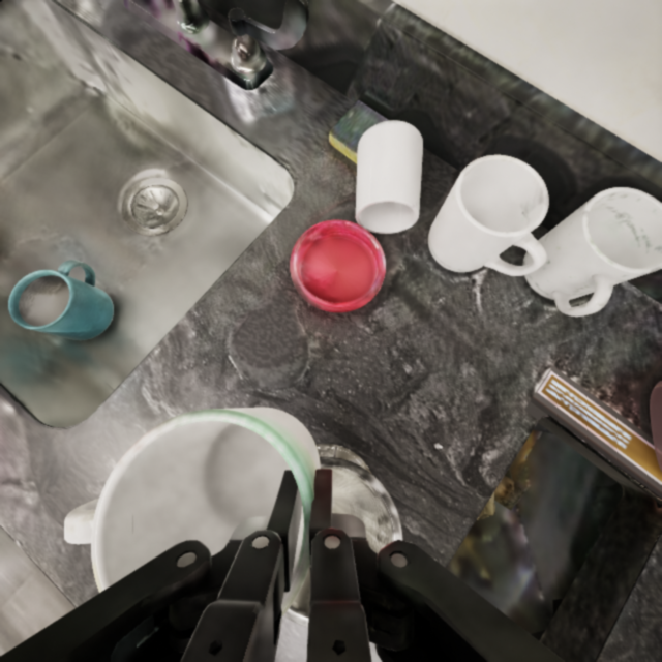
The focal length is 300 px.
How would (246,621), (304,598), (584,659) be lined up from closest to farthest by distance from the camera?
(246,621), (304,598), (584,659)

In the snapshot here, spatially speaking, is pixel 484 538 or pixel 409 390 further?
pixel 484 538

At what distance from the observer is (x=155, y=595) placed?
0.231 feet

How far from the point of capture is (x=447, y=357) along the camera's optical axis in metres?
0.319

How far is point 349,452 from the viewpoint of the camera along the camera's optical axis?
0.972 ft

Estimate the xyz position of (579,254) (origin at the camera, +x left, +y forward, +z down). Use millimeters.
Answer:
(-219, 261, -67)

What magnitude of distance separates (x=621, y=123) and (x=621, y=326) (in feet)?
0.657

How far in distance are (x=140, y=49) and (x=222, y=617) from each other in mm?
600

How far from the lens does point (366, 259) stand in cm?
33.5

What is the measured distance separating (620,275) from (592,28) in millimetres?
188

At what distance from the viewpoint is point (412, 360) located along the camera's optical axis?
0.318 m

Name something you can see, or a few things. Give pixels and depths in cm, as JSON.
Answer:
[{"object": "teal mug", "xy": [33, 299], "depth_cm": 41.6}, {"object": "white mug", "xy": [464, 233], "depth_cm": 26.7}, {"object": "round red dish", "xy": [326, 252], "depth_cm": 33.5}]

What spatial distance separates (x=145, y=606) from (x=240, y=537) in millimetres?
29

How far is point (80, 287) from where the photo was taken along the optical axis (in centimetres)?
41.0

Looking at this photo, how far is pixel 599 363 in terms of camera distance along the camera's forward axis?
0.319 meters

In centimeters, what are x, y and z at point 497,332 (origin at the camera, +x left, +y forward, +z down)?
(-18.1, 32.5, 0.2)

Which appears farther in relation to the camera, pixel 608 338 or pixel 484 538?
pixel 484 538

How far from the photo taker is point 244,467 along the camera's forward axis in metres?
0.187
